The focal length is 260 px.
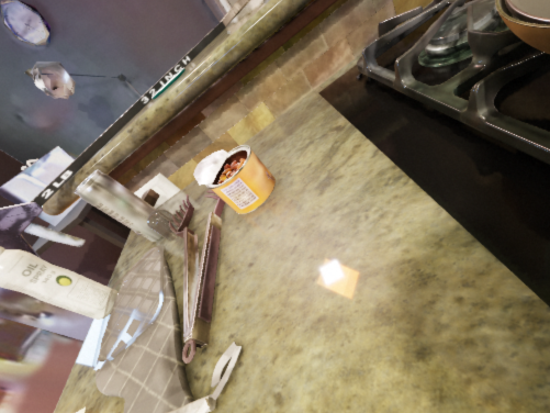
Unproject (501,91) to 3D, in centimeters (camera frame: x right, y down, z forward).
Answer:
(23.3, -11.7, 25.4)

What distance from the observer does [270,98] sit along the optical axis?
0.554 meters

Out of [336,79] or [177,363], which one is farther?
[336,79]

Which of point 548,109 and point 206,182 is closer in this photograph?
point 548,109

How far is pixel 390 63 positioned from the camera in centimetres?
43.2

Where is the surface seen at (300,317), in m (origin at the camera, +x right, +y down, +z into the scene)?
(0.024, 0.103, 0.229)

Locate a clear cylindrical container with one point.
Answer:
(121, 199)

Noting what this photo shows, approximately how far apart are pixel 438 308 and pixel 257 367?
0.158m

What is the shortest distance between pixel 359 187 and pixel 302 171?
0.363ft

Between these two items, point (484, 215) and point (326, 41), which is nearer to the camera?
point (484, 215)

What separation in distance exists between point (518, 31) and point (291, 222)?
0.249m

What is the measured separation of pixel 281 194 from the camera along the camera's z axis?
1.233 ft

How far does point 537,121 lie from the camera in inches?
8.28

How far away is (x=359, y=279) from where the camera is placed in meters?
0.218

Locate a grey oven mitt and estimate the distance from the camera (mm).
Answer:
[143, 376], 289 mm

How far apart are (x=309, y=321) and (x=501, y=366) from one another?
133 mm

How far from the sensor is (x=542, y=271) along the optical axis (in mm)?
146

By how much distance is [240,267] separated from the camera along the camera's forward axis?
1.070 feet

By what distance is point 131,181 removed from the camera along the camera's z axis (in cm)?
61.9
